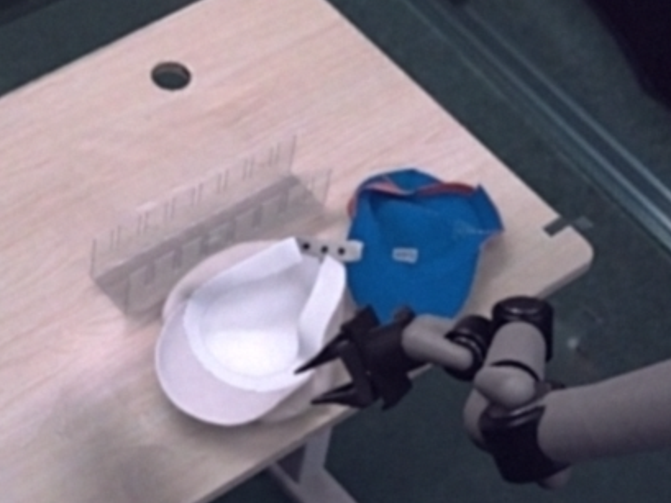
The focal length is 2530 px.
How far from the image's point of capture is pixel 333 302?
2.81 m

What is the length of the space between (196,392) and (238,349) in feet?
0.33

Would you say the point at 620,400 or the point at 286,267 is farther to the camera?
the point at 286,267

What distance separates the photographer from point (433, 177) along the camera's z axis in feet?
9.99

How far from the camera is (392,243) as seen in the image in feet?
9.73

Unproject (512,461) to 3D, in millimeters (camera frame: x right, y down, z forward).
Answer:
(161, 190, 2300)

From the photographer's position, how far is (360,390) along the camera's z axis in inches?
104.57

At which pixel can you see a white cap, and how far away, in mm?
[217, 336], 2845 mm

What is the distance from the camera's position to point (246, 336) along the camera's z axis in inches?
112.27

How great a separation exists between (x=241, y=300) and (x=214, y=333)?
6.0cm

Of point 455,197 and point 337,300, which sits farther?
point 455,197

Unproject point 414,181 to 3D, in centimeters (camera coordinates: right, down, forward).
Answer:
(9.4, -8.5, 303.9)

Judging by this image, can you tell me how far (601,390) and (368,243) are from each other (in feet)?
2.34

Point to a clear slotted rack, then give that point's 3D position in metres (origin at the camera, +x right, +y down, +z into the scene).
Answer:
(138, 279), at (-0.219, 0.031, 2.816)

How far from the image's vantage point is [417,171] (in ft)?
9.99

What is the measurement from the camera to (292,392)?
9.025ft

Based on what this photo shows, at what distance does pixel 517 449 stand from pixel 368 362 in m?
0.38

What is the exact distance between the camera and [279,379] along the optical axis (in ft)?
9.18

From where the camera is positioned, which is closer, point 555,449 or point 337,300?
point 555,449
